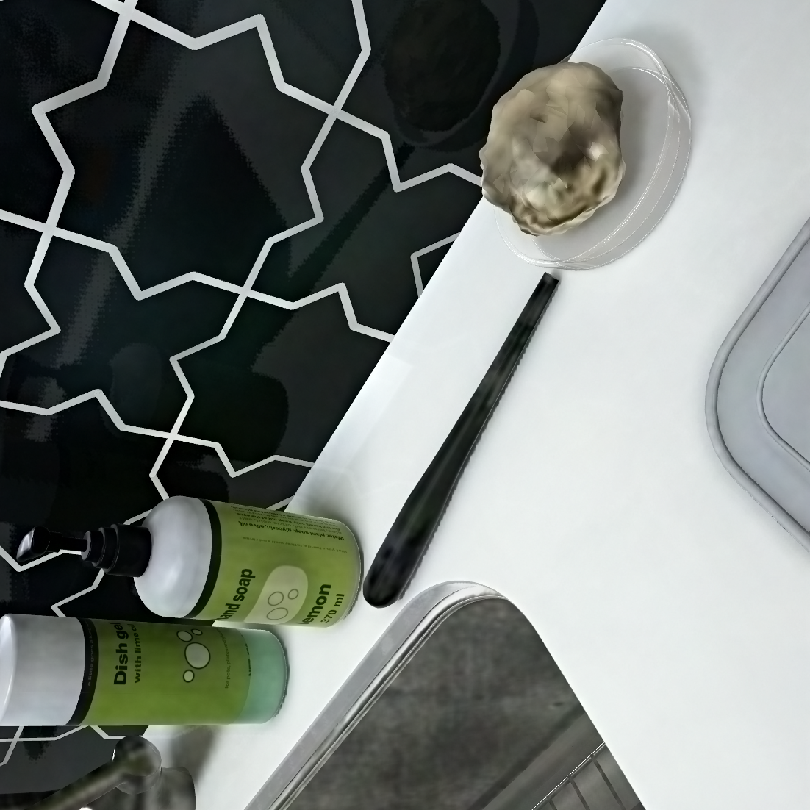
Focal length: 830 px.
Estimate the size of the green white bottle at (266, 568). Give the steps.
Real size ≈ 12.6 cm
Endpoints: (150, 553), (359, 581)
Size in the image = √((359 - 150)² + (581 - 553)²) = 211 px
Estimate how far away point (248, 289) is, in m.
0.460
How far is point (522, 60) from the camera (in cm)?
42.6
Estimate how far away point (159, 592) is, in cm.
44.2
